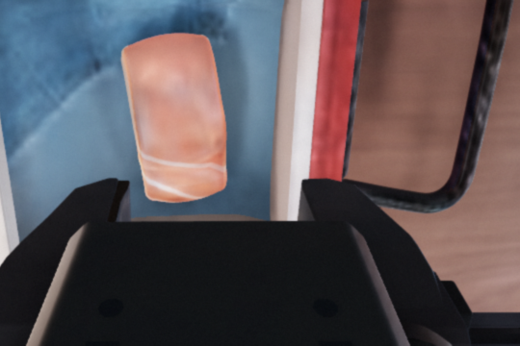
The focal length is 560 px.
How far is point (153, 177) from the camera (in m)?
0.182
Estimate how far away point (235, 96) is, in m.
0.194
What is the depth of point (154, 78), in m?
0.165
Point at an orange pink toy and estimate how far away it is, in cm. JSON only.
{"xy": [163, 138], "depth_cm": 17.0}
